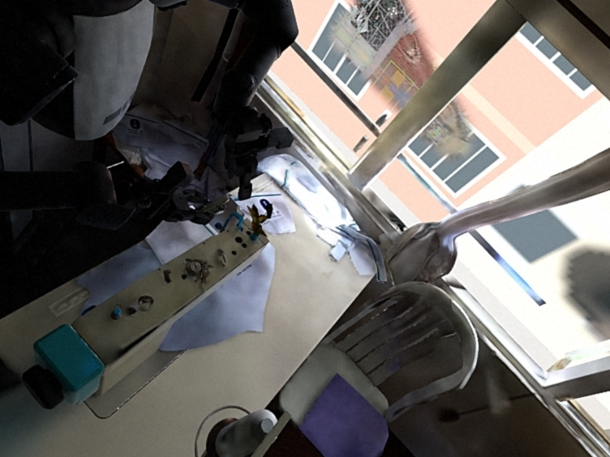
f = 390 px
The Euclidean distance from the chair at pixel 446,322 to the spot at pixel 390,323 measures 0.20 meters.
The camera's distance to the chair at pixel 446,322 comes out to 1.41 meters.
Between the spot at pixel 111,313 and the purple cloth at pixel 363,436, the distance is 1.07 meters.
The camera sees the purple cloth at pixel 363,436 at a depth of 1.39 meters.
